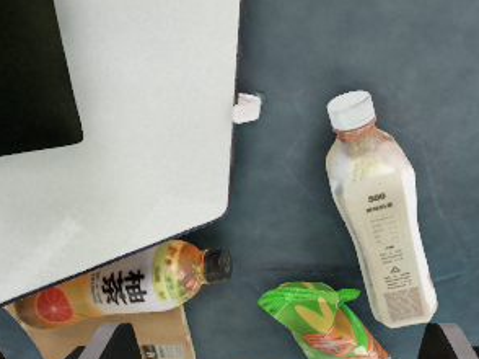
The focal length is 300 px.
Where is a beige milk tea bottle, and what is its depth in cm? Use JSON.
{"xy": [395, 283], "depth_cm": 25.1}
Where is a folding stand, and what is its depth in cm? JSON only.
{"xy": [246, 113], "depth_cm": 20.3}
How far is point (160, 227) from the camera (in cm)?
21.5
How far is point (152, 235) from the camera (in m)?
0.21
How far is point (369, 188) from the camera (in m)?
0.20
